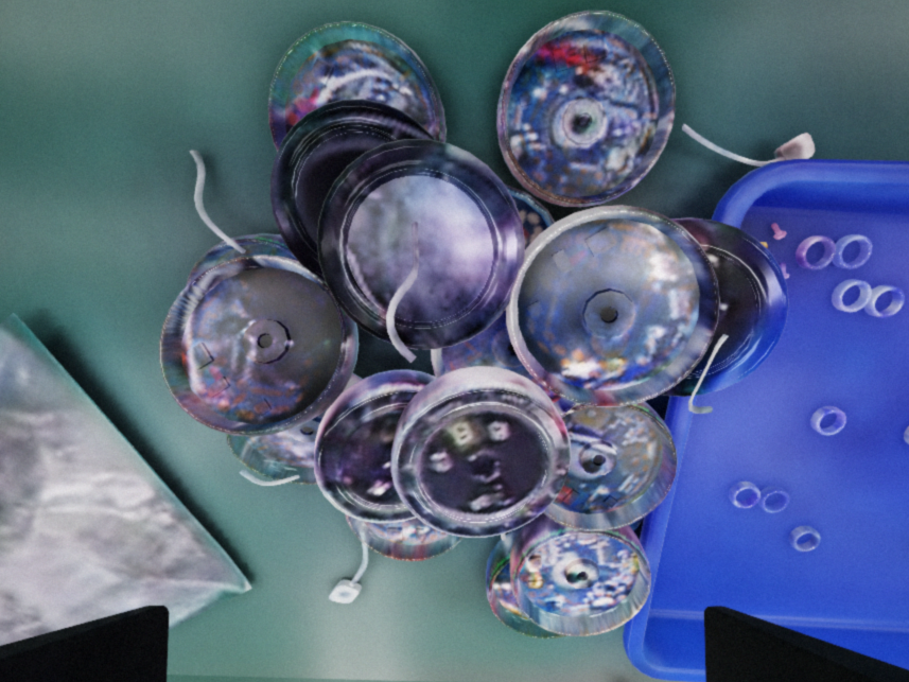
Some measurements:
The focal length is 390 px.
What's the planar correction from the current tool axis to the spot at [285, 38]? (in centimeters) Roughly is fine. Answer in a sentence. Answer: To line the gripper up with the spot at [285, 38] in its own frame, it should move 7 centimeters to the left and 16 centimeters up.
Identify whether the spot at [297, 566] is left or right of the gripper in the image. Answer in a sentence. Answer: To reach the spot at [297, 566], the hand has to go left.
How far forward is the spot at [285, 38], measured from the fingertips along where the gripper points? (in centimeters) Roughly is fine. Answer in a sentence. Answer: The forward offset of the spot at [285, 38] from the gripper's fingertips along the gripper's axis is 8 centimeters.
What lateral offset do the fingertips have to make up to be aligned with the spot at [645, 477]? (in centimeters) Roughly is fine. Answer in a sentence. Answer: The sideways correction needed to align the end effector with the spot at [645, 477] is 8 centimeters to the right.
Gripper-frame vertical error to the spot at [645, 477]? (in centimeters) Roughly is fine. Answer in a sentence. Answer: The gripper's vertical error to the spot at [645, 477], expressed in its own frame, is 1 centimeter down.
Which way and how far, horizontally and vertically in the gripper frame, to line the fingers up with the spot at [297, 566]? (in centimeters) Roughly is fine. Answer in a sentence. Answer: In the gripper's own frame, pointing the fingers straight at the spot at [297, 566] calls for a shift of 10 centimeters to the left and 8 centimeters down.
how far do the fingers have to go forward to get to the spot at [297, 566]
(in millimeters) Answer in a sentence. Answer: Along the tool axis, the spot at [297, 566] sits beyond the tool tip by 166 millimeters.
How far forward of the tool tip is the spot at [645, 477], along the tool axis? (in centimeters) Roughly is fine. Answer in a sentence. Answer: The remaining forward travel before the fingers are even with the spot at [645, 477] is 11 centimeters.
